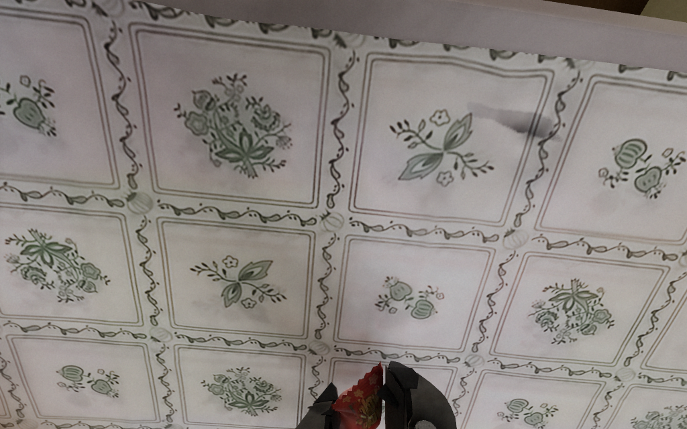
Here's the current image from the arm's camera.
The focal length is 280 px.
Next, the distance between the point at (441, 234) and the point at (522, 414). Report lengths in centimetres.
15.8 cm.
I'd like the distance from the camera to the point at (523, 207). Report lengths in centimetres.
14.7 cm.
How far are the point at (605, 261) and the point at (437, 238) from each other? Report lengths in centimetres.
9.7 cm.
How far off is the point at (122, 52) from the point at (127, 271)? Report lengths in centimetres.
11.3 cm.
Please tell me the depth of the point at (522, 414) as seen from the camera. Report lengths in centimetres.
19.9 cm.
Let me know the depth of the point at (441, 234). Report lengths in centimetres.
15.2 cm.
